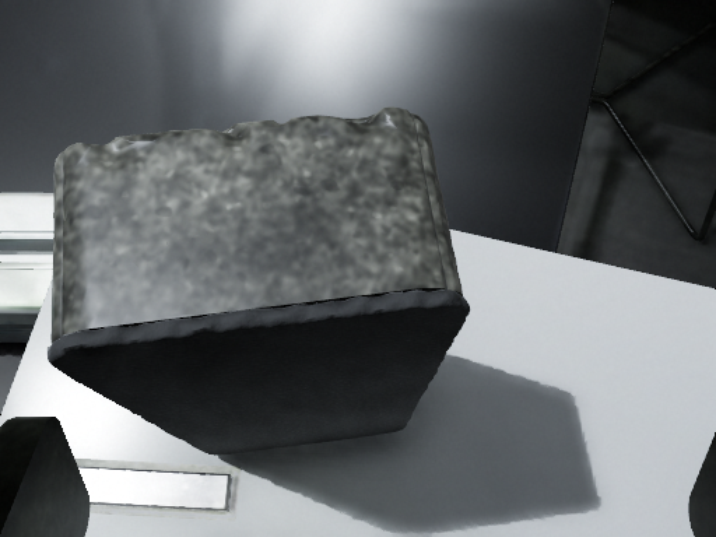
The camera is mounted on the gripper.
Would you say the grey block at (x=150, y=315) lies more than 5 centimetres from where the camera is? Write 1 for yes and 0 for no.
1

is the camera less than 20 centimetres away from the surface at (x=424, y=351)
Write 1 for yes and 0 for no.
1

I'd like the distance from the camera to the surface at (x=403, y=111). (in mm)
Its depth is about 102 millimetres.

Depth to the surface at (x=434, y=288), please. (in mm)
About 94 millimetres.

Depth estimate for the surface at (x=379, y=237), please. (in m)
Somewhere near 0.095 metres.

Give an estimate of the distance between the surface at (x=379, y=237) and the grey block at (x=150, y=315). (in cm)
I'd say 2.8 centimetres.

